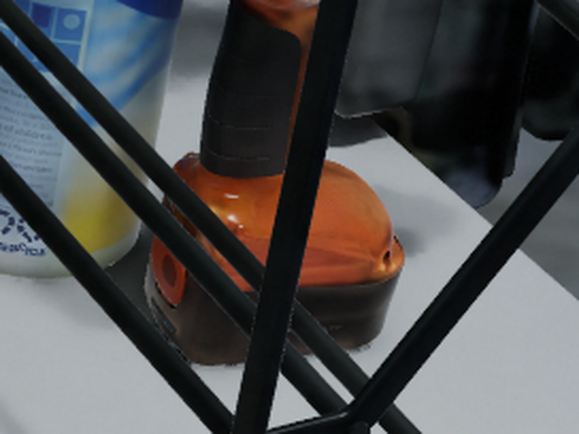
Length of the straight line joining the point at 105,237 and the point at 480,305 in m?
0.18
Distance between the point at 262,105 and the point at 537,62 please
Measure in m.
0.33
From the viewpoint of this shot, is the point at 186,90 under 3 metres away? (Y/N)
Y
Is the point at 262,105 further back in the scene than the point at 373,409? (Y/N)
Y
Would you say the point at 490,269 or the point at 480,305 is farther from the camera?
point at 480,305
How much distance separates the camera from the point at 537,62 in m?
1.84
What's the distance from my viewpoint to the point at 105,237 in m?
1.63
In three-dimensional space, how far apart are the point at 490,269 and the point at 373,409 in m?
0.06
